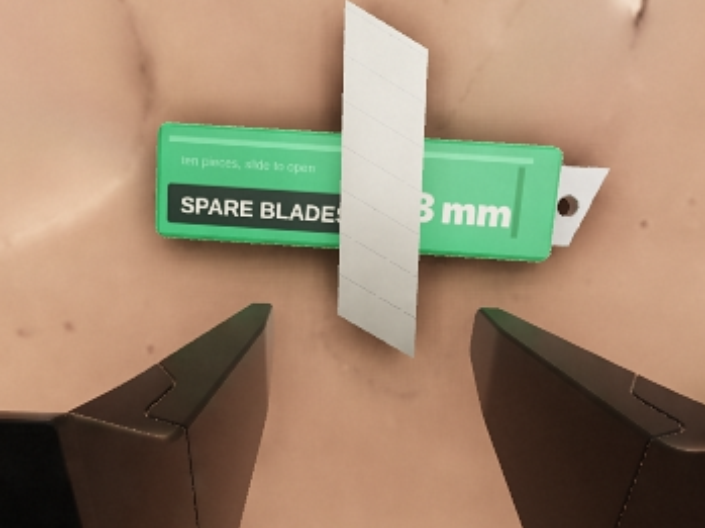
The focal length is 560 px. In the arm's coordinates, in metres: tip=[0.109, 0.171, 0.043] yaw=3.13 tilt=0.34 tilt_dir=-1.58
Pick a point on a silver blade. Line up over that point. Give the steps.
Silver blade: pixel (366, 128)
Spot straight below the gripper: (365, 318)
Gap right in the picture ≈ -0.001 m
Gap up in the picture ≈ 0.042 m
Picture right, in the arm's axes = (cos(yaw), sin(yaw)) = (cos(3.13), sin(3.13)) = (-1.000, 0.012)
Picture up, in the arm's axes = (-sin(yaw), cos(yaw)) = (-0.012, -1.000)
Move = gap right * picture right + gap up * picture up = -0.001 * (-1.000, 0.012) + 0.042 * (-0.012, -1.000) = (0.000, -0.042) m
Goal = tip + move = (0.109, 0.171) + (0.000, -0.042) = (0.109, 0.129) m
Distance to move = sqrt(0.000^2 + (-0.042)^2) = 0.042 m
Lined up before the move (within 0.02 m)? 0.042 >= 0.02, so no
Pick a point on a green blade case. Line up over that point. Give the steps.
Green blade case: pixel (269, 203)
Spot straight below the gripper: (365, 318)
Gap right in the picture ≈ -0.023 m
Gap up in the picture ≈ 0.026 m
Picture right, in the arm's axes = (cos(yaw), sin(yaw)) = (cos(3.13), sin(3.13)) = (-1.000, 0.012)
Picture up, in the arm's axes = (-sin(yaw), cos(yaw)) = (-0.012, -1.000)
Move = gap right * picture right + gap up * picture up = -0.023 * (-1.000, 0.012) + 0.026 * (-0.012, -1.000) = (0.023, -0.026) m
Goal = tip + move = (0.109, 0.171) + (0.023, -0.026) = (0.132, 0.145) m
Distance to move = sqrt(0.023^2 + (-0.026)^2) = 0.035 m
Lined up before the move (within 0.02 m)? 0.035 >= 0.02, so no
